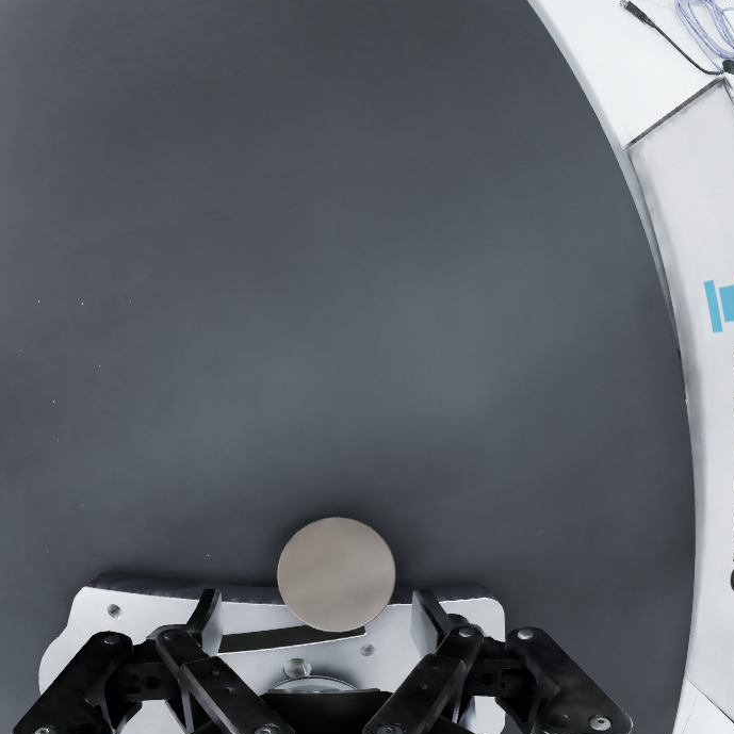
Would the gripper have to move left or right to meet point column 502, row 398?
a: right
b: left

a

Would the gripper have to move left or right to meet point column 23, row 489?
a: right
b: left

b

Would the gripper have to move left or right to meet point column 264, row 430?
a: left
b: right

a

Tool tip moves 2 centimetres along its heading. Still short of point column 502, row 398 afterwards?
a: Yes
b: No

a

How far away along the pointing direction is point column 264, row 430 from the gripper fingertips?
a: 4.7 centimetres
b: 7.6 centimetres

a

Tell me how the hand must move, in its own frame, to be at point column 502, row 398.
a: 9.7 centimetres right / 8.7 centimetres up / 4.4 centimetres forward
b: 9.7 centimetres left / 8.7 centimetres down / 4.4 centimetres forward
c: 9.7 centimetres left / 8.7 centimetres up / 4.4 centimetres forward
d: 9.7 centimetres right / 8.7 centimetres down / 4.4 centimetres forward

a

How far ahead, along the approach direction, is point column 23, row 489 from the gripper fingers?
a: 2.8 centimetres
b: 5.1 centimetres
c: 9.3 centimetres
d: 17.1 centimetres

b

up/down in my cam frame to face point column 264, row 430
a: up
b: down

a

